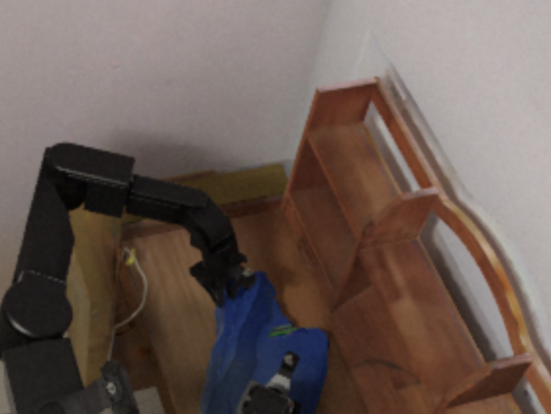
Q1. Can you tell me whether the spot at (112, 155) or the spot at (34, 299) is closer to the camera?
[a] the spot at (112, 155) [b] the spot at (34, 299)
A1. b

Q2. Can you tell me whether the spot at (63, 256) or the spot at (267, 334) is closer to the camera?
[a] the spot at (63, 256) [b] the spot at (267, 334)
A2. a

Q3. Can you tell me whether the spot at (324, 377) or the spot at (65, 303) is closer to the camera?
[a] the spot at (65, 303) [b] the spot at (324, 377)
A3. a

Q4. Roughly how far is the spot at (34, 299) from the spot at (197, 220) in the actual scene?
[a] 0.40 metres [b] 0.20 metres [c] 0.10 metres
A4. a

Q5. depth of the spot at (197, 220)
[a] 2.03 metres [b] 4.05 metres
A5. a

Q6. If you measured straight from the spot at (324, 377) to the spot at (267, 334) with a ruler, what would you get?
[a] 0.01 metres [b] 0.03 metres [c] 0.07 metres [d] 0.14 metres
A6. d

